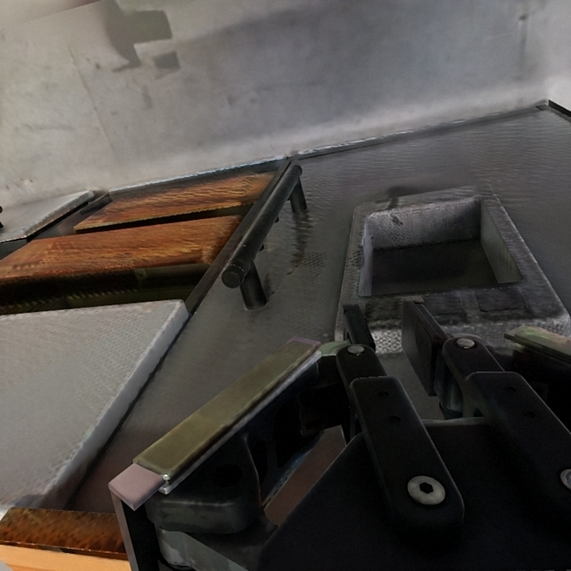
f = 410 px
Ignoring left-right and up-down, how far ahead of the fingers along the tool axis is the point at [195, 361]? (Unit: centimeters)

5.4cm

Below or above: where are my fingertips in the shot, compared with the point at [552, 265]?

below

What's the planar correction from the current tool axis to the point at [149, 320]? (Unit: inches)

5.1in left, 1.6in down

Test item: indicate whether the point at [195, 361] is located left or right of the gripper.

left

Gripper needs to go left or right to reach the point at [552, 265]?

right

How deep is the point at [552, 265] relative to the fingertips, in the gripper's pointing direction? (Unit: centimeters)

7.1cm

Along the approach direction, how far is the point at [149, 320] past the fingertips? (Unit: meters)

0.088m

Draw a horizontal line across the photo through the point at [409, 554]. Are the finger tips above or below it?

above

